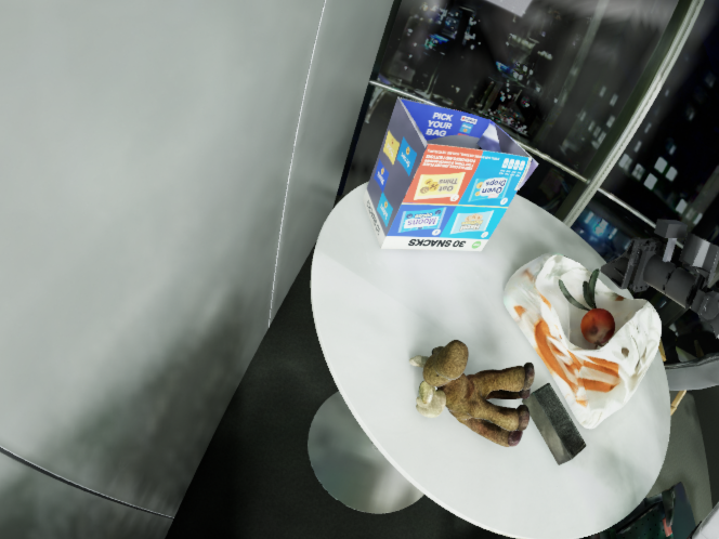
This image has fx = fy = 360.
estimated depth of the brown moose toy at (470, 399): 41 centimetres
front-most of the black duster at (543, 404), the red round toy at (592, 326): The black duster
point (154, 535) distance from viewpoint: 80 centimetres
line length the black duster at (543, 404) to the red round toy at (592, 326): 24 centimetres
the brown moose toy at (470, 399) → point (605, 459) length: 33 centimetres
